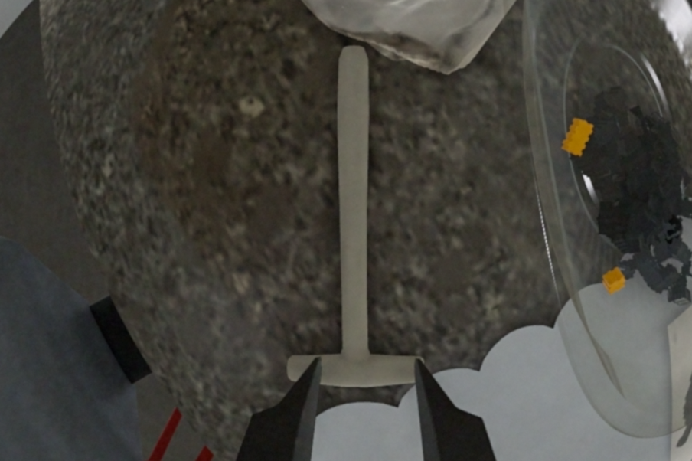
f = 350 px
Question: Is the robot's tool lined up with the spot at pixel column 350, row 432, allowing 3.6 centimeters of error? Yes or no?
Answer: No.

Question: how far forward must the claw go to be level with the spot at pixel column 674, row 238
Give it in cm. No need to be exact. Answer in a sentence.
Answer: Along where the gripper points, the separation between its tips and the spot at pixel column 674, row 238 is 2 centimeters.

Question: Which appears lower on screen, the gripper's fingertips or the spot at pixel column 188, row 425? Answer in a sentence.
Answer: The spot at pixel column 188, row 425 is lower in the camera image.

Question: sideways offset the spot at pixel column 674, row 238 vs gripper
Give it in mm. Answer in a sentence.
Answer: The TCP must translate sideways to align with the spot at pixel column 674, row 238, by 140 millimeters to the right.

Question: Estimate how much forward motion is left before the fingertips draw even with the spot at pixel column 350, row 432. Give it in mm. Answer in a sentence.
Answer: The fingertips would draw level with the spot at pixel column 350, row 432 after a forward move of 14 millimeters.

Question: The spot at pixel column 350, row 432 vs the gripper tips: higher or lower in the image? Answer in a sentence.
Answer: The spot at pixel column 350, row 432 is lower in the image.

